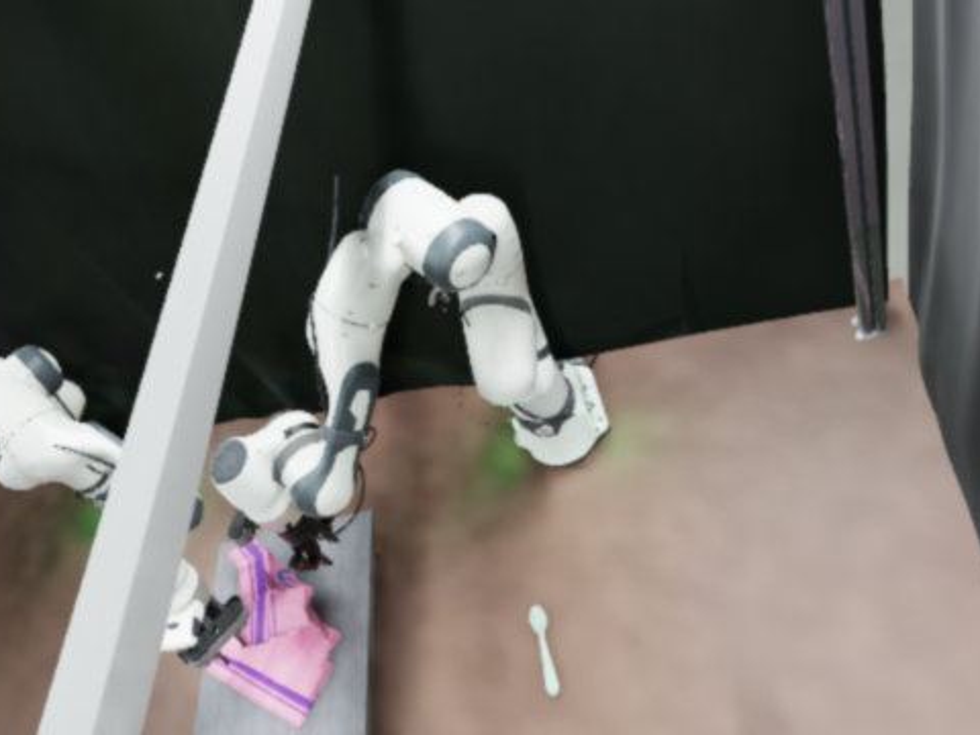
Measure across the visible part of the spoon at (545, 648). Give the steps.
Real size ≈ 15.5 cm
Opposite edges: (535, 606), (556, 693)
Size in pixels = √((556 − 535)² + (693 − 606)²) = 89 px
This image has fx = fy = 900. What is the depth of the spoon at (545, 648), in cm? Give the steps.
Depth = focal length × real size / size in pixels = 900 × 15.5 / 89 = 156.7 cm
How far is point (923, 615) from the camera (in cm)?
134.7
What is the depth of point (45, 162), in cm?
160.6
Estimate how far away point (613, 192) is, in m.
1.538
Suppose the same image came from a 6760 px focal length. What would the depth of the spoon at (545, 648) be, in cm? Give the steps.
Depth = focal length × real size / size in pixels = 6760 × 15.5 / 89 = 1177.3 cm
